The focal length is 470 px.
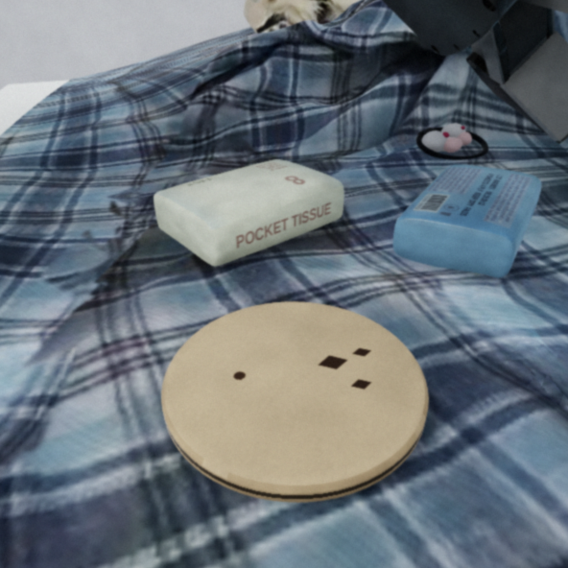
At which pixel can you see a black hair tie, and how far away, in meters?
[438,138], 0.303 meters

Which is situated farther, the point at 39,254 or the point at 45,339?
the point at 39,254

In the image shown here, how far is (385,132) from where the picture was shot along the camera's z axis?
328mm

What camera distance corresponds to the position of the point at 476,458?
4.32 inches

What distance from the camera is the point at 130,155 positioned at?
312 millimetres

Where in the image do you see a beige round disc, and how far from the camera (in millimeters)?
(287, 425), 111 millimeters

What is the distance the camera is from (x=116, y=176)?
11.10 inches

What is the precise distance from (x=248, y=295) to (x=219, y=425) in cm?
6.6

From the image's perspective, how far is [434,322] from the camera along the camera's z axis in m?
0.152

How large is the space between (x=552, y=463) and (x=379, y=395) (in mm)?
40

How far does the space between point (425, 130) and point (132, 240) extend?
220 millimetres

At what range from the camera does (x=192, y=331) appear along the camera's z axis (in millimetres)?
152

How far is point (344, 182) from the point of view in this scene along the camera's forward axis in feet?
0.878

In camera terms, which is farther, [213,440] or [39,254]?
[39,254]

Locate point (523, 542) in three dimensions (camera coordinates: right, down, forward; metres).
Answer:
(0.047, 0.051, 0.093)

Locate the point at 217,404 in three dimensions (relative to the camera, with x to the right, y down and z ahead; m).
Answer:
(-0.017, 0.030, 0.116)

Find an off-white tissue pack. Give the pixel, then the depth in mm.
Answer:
[227,206], 188 mm

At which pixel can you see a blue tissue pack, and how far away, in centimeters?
(471, 237), 17.4 centimeters

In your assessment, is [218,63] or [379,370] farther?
[218,63]

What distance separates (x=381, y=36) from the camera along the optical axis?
1.049ft

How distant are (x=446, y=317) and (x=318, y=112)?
21.9 centimetres
